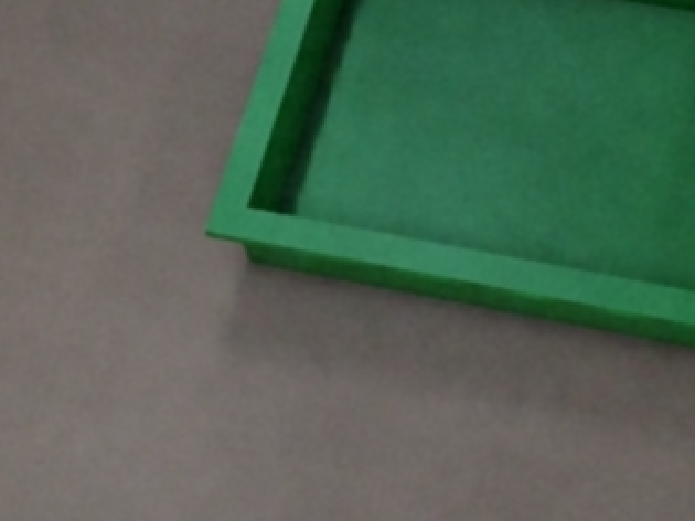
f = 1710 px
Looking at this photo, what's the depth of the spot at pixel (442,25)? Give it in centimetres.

123

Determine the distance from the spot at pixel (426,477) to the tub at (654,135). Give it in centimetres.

29

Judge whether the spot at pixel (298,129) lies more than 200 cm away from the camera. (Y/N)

N

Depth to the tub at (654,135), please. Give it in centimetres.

117

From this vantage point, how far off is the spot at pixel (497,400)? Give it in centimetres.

110

